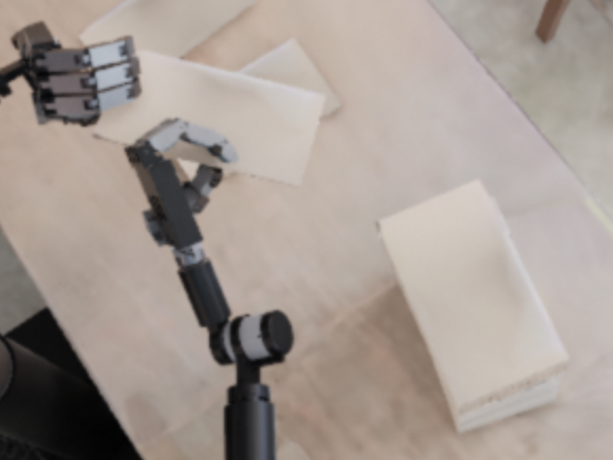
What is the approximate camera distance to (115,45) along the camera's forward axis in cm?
152.3

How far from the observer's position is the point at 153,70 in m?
1.628

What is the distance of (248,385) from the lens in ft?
4.786

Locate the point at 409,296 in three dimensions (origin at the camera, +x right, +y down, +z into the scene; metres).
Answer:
(0.153, 0.100, 1.546)

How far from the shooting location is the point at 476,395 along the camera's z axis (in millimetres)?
1477

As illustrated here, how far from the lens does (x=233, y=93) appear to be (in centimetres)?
161.8

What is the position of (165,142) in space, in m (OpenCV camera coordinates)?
(-0.189, -0.117, 1.441)

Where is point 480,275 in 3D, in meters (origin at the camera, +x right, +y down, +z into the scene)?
(0.261, 0.068, 1.542)

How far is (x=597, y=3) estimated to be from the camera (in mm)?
2520

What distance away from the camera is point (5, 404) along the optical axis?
1.751 meters

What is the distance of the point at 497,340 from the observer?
150.2cm

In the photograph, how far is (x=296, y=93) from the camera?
162.7 cm
